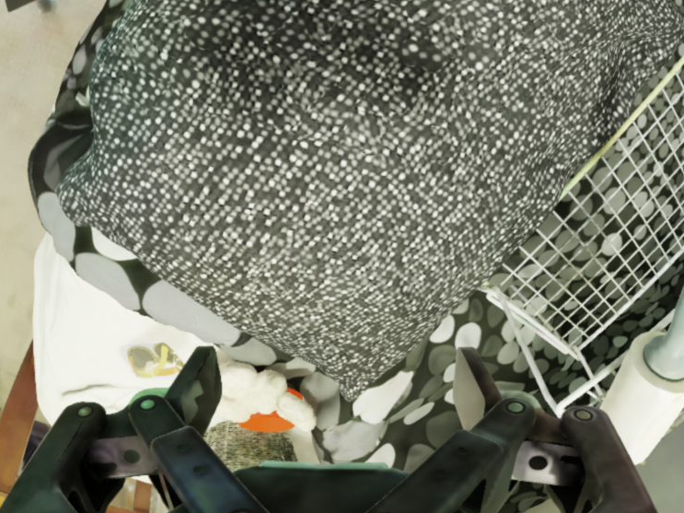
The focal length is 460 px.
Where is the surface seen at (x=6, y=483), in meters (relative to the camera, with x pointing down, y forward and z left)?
(0.431, 0.665, 0.667)

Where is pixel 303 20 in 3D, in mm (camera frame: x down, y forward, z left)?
(-168, 301, 28)

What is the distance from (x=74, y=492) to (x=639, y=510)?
131 mm

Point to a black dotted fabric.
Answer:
[323,122]

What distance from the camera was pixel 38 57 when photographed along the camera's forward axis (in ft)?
3.388

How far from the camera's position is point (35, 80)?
1.066 meters

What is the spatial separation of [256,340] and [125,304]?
7.47 inches

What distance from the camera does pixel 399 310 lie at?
44.6 centimetres

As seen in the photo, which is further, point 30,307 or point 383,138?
point 30,307

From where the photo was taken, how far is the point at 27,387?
86.0cm

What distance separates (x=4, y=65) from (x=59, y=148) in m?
0.941

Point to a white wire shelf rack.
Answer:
[512, 304]

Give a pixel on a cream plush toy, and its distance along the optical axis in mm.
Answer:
[238, 396], 657 mm

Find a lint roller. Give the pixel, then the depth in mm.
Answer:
(660,359), 263 mm

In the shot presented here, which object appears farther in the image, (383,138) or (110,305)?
(110,305)

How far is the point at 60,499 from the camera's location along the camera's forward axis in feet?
0.253

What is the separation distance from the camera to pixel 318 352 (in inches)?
19.05

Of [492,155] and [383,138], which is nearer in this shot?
[383,138]

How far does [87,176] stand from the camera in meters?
0.374

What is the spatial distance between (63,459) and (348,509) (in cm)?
6.9

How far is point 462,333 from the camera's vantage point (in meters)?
0.736

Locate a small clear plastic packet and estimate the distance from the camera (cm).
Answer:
(154, 354), 62.8 cm
